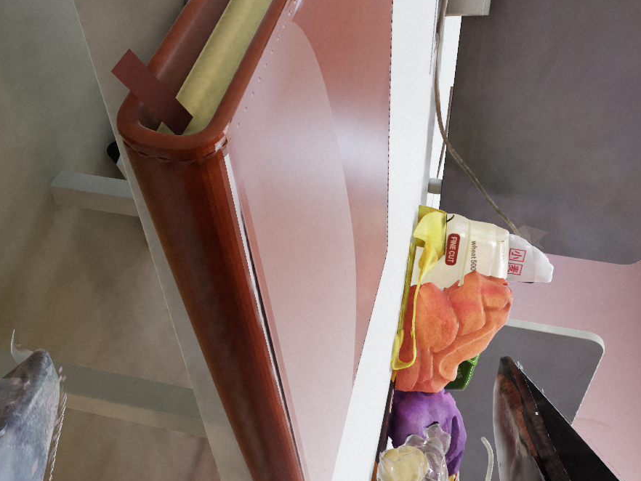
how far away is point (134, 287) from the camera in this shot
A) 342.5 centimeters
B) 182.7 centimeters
B
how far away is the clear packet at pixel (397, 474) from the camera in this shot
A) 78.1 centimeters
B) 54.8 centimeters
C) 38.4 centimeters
A
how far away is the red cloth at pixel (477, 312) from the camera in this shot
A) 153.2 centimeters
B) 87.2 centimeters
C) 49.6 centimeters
B
